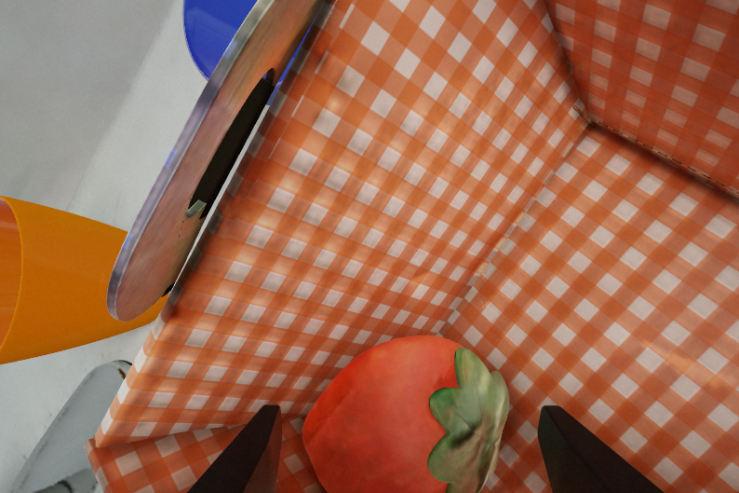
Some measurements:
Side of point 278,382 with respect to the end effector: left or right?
Left
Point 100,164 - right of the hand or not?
No
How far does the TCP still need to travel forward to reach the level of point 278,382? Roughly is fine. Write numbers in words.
One inch
